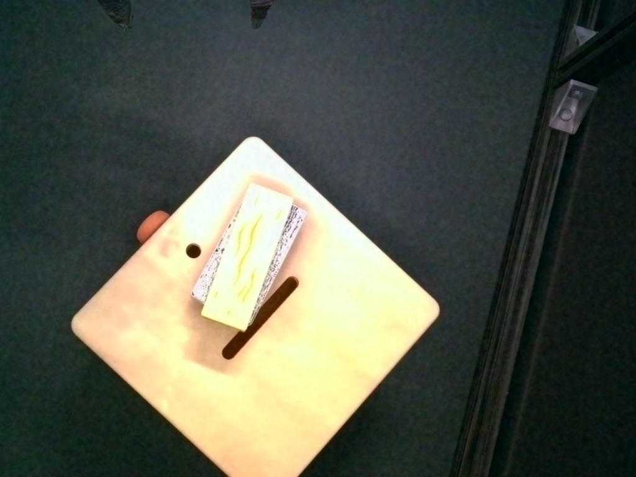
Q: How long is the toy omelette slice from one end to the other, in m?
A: Maybe 0.08 meters.
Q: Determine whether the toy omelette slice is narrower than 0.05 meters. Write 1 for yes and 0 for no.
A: 1
